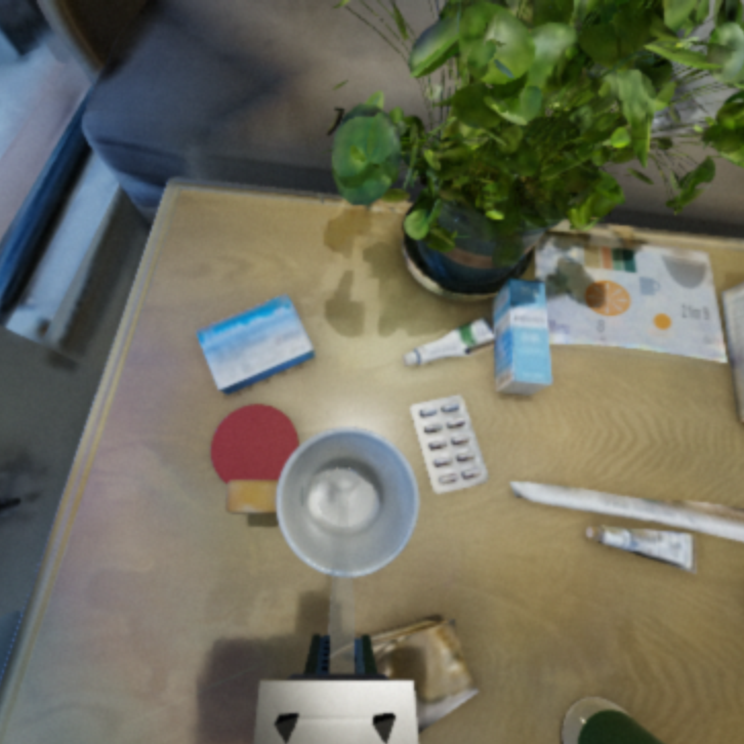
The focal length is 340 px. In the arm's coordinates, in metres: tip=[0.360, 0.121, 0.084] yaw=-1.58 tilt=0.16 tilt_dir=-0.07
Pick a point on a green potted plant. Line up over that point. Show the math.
Green potted plant: at (482, 220)
Going straight down, the gripper lands at: (341, 570)
Gap right in the image ≈ 0.119 m
Gap up in the image ≈ 0.289 m
Image right, in the arm's axes = (cos(yaw), sin(yaw)) = (cos(-1.58), sin(-1.58)) = (-0.009, -1.000)
Image up, in the arm's axes = (-sin(yaw), cos(yaw)) = (1.000, -0.009)
Move = gap right × image right + gap up × image up = 0.119 × (-0.009, -1.000) + 0.289 × (1.000, -0.009) = (0.288, -0.122) m
Target = tip + move = (0.360, 0.121) + (0.288, -0.122) = (0.648, -0.001) m
Length of the move = √(0.288² + (-0.122)²) = 0.313 m
Lined up before the move (within 0.02 m)? 0.313 ≥ 0.02, so no
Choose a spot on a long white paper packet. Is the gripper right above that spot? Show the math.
Long white paper packet: at (718, 517)
Going straight down, the gripper lands at: (341, 570)
Gap right in the image ≈ 0.365 m
Gap up in the image ≈ 0.044 m
Image right, in the arm's axes = (cos(yaw), sin(yaw)) = (cos(-1.58), sin(-1.58)) = (-0.009, -1.000)
Image up, in the arm's axes = (-sin(yaw), cos(yaw)) = (1.000, -0.009)
Move = gap right × image right + gap up × image up = 0.365 × (-0.009, -1.000) + 0.044 × (1.000, -0.009) = (0.041, -0.365) m
Target = tip + move = (0.360, 0.121) + (0.041, -0.365) = (0.401, -0.244) m
Length of the move = √(0.041² + (-0.365)²) = 0.367 m
Lined up (within 0.02 m)? 0.367 ≥ 0.02, so no
